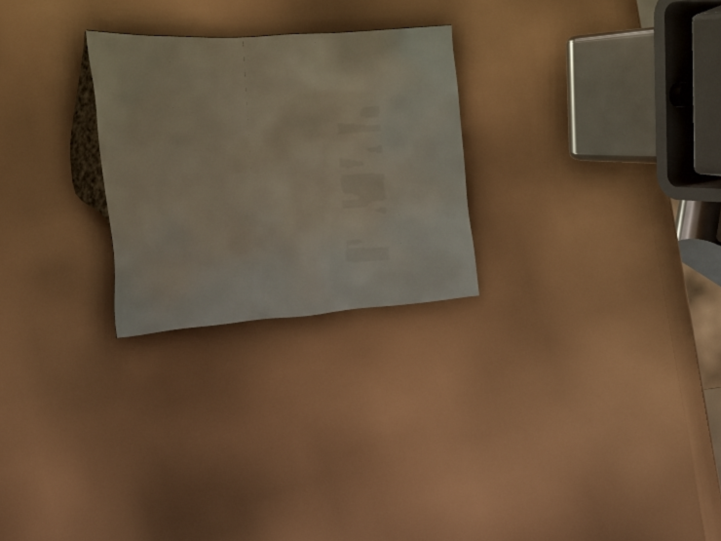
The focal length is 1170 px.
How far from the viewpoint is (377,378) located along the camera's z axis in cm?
21.7

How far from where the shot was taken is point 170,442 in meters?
0.213

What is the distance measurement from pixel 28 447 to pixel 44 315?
0.024m

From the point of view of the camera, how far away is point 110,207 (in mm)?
211

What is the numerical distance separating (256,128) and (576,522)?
0.094 meters

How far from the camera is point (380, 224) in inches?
8.59

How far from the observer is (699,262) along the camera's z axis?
0.927ft

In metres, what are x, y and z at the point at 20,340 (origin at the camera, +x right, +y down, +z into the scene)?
(-0.063, 0.013, 0.214)

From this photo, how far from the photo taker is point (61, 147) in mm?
218

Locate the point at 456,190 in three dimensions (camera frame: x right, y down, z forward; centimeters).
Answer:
(1.8, -1.5, 22.0)

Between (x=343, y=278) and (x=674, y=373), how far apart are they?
0.211 feet

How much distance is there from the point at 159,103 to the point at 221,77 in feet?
0.042

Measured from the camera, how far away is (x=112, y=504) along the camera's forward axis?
212 mm

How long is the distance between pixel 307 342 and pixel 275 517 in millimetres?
32

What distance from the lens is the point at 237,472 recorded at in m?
0.213

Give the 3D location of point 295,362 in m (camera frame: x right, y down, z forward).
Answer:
(-0.012, 0.017, 0.216)

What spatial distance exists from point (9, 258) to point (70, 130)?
0.088ft

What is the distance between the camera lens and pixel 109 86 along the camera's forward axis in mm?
212
